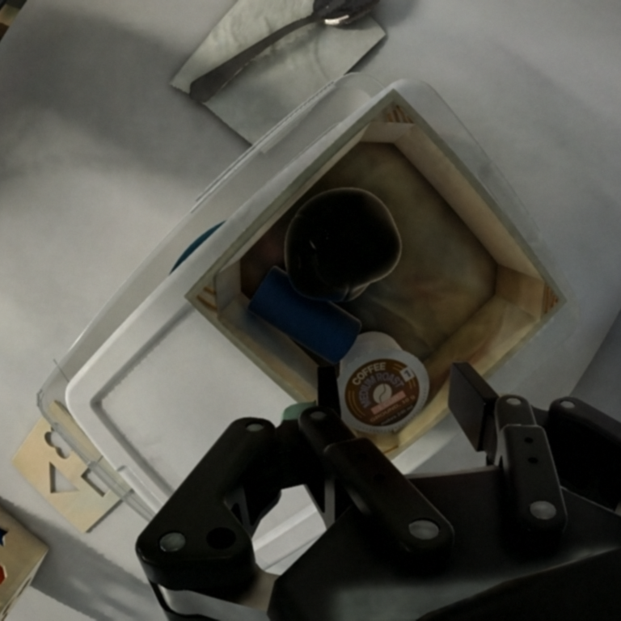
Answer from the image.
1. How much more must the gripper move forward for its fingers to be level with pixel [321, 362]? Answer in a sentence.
For the fingertips to be even with pixel [321, 362], the arm must advance 78 mm.
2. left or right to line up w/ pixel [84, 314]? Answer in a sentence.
The lateral correction needed for pixel [84, 314] is to the left.
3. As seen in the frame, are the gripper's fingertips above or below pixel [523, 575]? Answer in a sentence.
In the frame, the gripper's fingertips are above pixel [523, 575].
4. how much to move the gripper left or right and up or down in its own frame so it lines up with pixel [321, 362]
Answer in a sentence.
The sideways and vertical offset from the gripper's axis to pixel [321, 362] is 28 mm to the left and 20 mm down.
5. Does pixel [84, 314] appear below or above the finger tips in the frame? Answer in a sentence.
In the frame, pixel [84, 314] is above the finger tips.
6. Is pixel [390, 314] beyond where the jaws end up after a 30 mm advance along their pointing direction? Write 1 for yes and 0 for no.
1
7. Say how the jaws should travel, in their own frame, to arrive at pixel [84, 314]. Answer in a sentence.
The TCP reaches pixel [84, 314] after a tool-frame translation of 258 mm to the left, 21 mm down and 198 mm forward.
